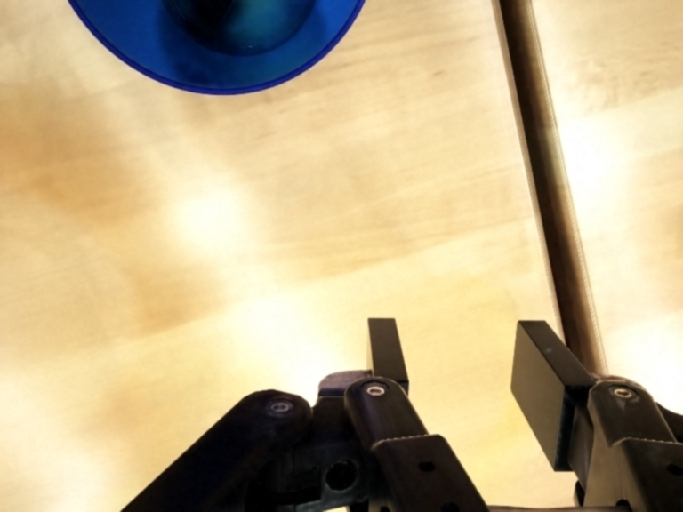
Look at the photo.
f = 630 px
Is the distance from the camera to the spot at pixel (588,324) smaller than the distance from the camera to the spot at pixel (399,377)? no
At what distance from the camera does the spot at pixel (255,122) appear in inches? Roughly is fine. 10 in
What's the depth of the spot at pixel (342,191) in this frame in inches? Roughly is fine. 11 in
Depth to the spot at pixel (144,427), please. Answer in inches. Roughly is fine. 12 in
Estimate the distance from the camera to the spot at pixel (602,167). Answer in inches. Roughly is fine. 11 in
